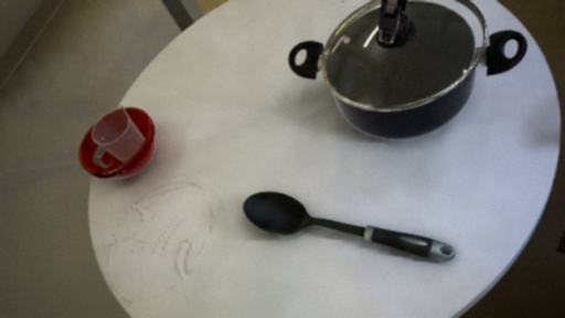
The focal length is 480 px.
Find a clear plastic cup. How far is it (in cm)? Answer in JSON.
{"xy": [128, 140], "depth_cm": 94.2}
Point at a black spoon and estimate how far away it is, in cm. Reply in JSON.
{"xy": [270, 204], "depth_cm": 82.7}
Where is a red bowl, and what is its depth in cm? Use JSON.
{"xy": [142, 162], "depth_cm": 95.8}
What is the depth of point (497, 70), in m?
0.722
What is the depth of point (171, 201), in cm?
92.8
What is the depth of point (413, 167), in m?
0.797
